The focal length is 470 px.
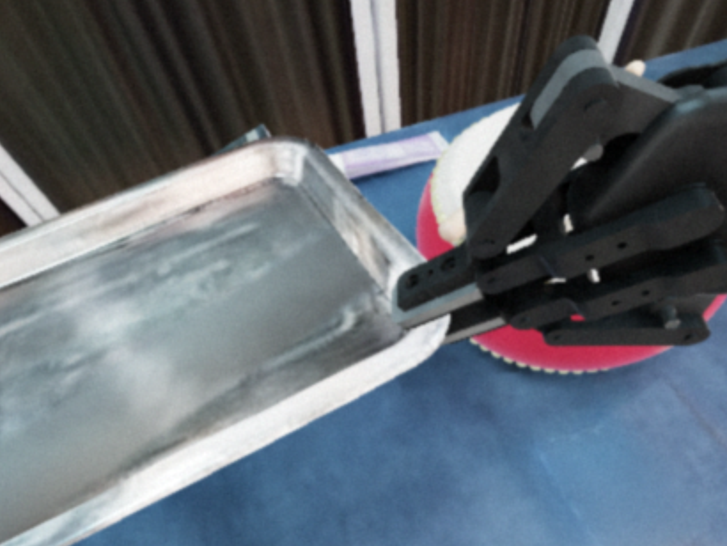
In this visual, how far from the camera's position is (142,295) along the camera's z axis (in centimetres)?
23.7

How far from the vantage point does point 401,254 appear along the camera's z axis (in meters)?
0.216

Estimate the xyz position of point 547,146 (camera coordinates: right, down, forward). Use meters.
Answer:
(0.046, -0.031, 0.128)

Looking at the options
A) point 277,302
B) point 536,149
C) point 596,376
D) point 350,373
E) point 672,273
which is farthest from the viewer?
point 596,376

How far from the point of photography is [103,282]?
24.5 cm

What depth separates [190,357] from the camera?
209mm

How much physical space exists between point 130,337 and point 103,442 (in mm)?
53

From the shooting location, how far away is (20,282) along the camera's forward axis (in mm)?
250

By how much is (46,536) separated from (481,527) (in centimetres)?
27.5

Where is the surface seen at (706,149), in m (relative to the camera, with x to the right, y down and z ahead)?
(0.086, -0.030, 0.128)

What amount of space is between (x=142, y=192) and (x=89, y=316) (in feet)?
0.249

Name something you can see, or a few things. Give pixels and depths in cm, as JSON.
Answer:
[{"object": "silver metal tray", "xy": [36, 350], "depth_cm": 21.9}]

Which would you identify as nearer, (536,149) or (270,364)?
(536,149)

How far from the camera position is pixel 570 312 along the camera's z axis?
0.581 ft

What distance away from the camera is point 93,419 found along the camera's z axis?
0.629 feet

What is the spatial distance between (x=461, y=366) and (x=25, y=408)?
12.26 inches

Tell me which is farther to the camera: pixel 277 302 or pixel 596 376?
pixel 596 376

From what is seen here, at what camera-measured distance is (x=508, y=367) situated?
0.398m
